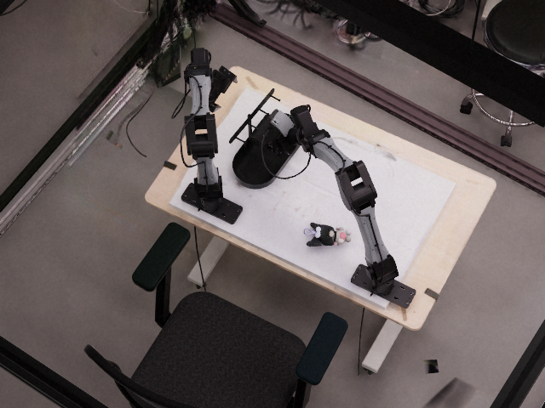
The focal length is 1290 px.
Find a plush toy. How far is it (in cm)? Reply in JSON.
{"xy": [328, 237], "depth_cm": 407.5}
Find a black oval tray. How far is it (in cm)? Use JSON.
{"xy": [255, 175], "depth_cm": 423.2}
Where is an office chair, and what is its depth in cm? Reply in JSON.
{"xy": [187, 362], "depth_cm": 414.4}
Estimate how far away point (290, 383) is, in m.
4.106
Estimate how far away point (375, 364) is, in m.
4.502
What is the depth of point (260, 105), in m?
4.139
